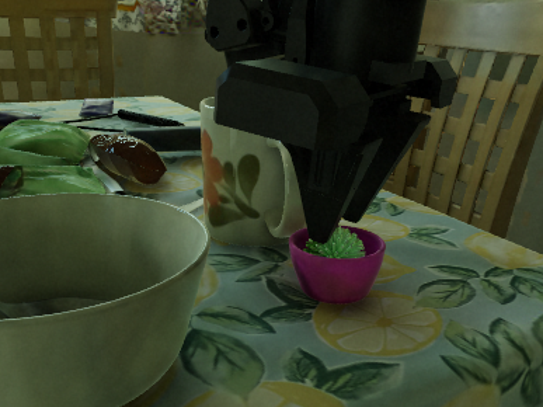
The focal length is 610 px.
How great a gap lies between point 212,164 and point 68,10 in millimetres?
1083

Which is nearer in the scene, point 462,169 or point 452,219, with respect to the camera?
point 452,219

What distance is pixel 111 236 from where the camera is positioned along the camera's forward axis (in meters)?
0.337

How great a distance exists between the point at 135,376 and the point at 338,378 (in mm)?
98

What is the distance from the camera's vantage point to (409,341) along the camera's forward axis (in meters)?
0.321

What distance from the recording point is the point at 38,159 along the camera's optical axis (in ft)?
1.854

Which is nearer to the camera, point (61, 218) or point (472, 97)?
point (61, 218)

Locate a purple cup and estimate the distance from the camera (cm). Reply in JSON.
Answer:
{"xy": [333, 287], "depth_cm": 34.7}

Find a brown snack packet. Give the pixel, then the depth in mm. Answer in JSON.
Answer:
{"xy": [131, 159], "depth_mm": 562}

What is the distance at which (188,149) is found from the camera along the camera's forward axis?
68.5cm

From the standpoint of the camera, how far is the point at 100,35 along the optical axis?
1377 millimetres

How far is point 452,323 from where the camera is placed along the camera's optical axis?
13.40 inches

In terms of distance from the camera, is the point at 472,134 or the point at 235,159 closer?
the point at 235,159

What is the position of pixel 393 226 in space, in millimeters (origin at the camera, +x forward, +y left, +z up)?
(492, -100, -19)

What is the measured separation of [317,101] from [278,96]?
1.8cm

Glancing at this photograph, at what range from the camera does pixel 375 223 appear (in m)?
0.496

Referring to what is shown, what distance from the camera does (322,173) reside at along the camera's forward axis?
321 millimetres

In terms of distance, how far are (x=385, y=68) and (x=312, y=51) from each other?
41mm

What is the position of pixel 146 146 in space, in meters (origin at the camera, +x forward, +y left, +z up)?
(0.574, 0.115, 0.052)
